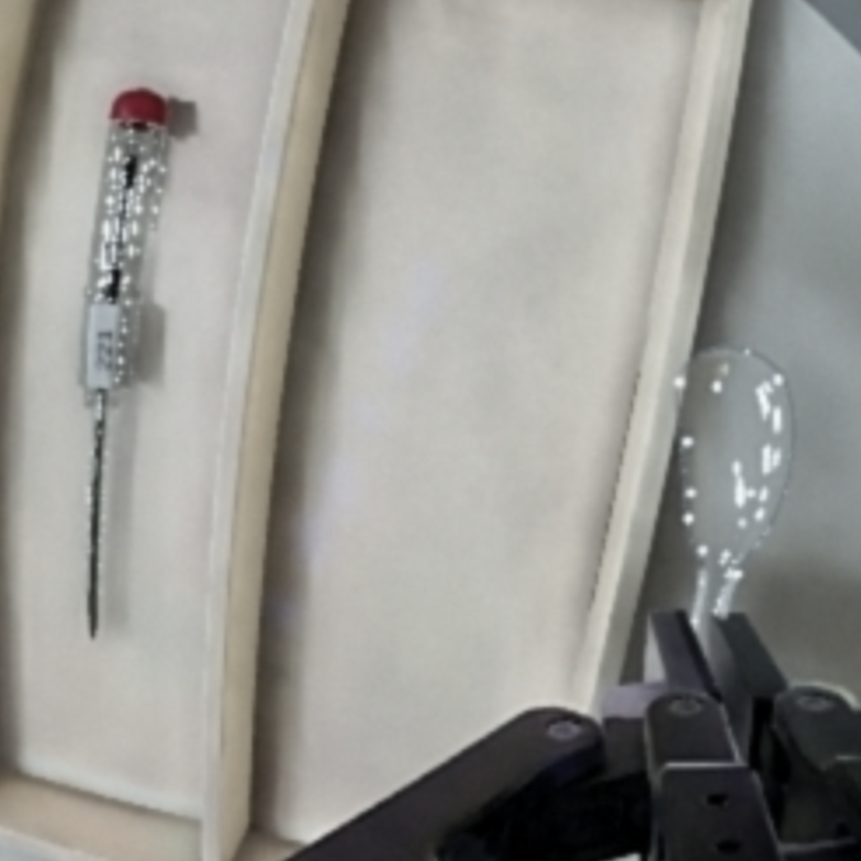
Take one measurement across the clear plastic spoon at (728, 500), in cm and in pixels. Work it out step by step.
Physical span ≈ 1.9 cm
Endpoints: (682, 500), (784, 500)
Span in the image = 784 - 682 = 102 px
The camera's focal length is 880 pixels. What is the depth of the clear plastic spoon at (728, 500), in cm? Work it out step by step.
Distance from the camera = focal length * physical span / span in the image = 880 * 1.9 / 102 = 16.4 cm
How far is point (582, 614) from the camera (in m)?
0.22
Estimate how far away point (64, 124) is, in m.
0.19
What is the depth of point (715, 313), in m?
0.21
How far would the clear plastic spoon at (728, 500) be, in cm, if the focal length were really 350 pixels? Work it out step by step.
Distance from the camera = focal length * physical span / span in the image = 350 * 1.9 / 102 = 6.5 cm
